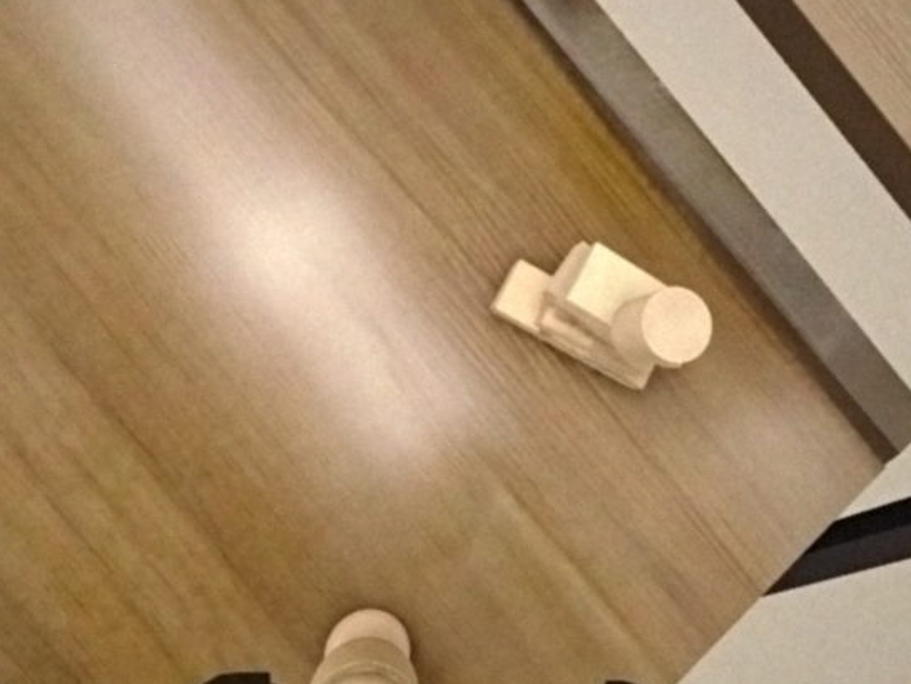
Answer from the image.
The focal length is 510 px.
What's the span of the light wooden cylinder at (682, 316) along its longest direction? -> ~40 millimeters
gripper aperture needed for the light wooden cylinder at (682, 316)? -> ~28 millimeters
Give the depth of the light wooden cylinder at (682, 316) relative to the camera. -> ~199 millimeters
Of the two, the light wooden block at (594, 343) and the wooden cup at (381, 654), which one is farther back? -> The light wooden block
